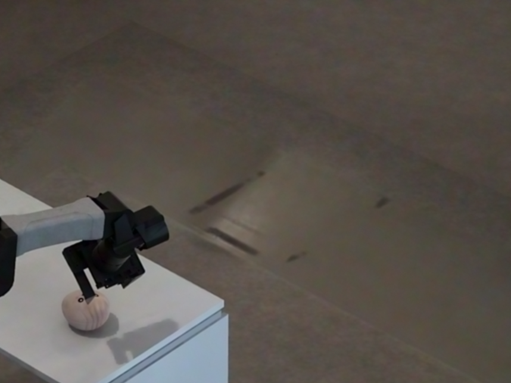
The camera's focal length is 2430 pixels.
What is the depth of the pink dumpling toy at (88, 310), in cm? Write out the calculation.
Real size ≈ 9.1 cm
Endpoints: (62, 309), (109, 311)
Apparent size = √((109 − 62)² + (311 − 309)²) = 47 px
Distance = focal length × real size ÷ apparent size = 2430 × 9.1 ÷ 47 = 470.5 cm
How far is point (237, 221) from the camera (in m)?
6.183
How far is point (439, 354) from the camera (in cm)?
572.7
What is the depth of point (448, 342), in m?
5.765
